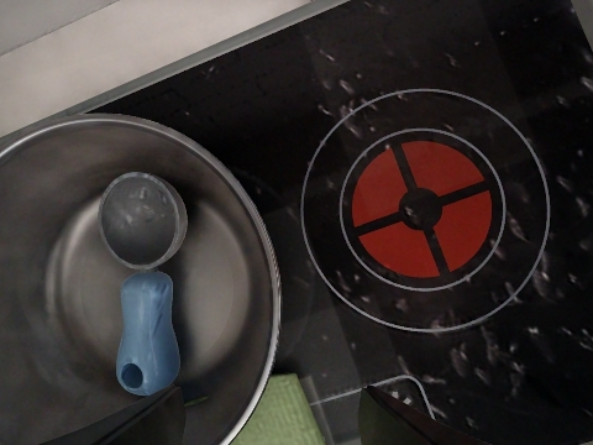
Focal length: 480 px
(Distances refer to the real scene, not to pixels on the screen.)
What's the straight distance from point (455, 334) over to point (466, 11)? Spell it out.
five inches
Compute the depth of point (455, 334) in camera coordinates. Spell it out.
seven inches
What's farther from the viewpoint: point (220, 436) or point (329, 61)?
point (329, 61)
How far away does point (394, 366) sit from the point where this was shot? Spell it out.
seven inches
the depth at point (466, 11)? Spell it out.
seven inches
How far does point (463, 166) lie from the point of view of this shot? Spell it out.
seven inches
